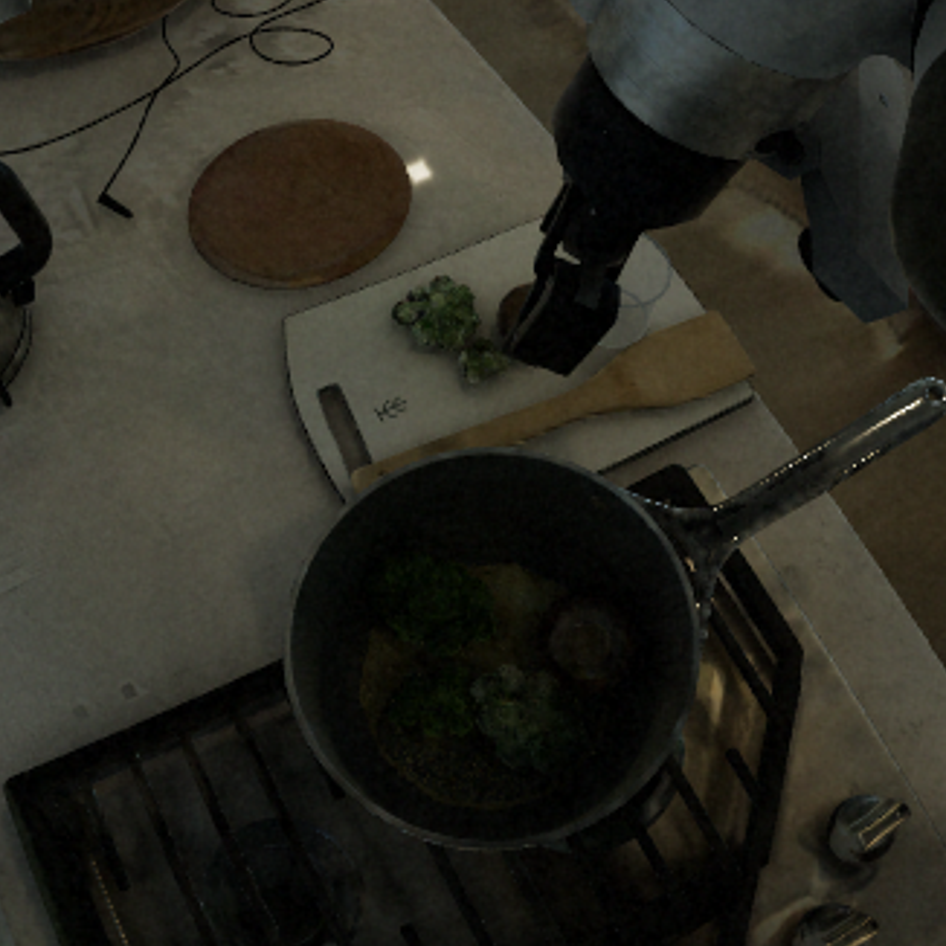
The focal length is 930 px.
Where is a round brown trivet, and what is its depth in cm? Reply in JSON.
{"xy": [326, 192], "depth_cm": 76.8}
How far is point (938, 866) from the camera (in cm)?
47.5
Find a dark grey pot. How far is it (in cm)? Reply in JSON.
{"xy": [393, 512], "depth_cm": 50.0}
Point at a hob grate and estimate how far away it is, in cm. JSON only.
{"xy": [42, 831], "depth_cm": 49.1}
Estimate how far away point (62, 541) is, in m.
0.634
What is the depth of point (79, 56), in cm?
89.9
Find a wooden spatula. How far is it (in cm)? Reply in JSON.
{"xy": [645, 372], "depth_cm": 64.9}
